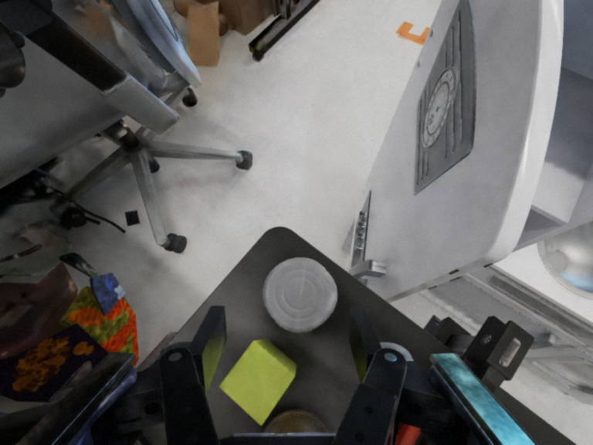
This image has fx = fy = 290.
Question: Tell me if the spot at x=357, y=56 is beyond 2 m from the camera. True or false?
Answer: false

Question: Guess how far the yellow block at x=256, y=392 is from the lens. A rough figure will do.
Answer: about 0.16 m

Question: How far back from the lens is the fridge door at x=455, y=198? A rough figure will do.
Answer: about 0.17 m

